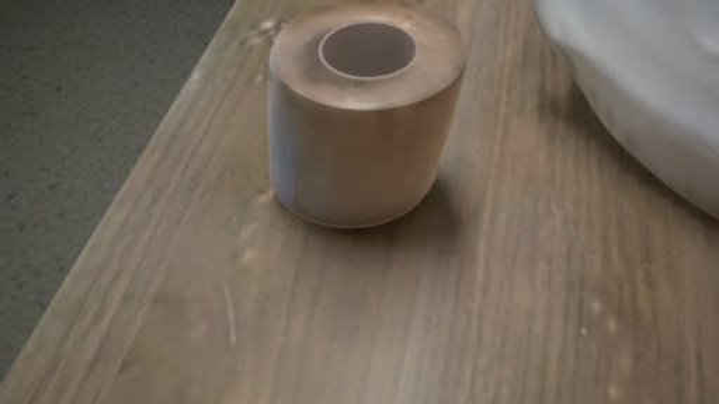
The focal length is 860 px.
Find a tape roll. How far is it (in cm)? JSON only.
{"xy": [348, 152], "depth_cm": 23.8}
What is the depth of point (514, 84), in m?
0.327
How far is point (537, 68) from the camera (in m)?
0.334
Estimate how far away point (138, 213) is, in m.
0.282
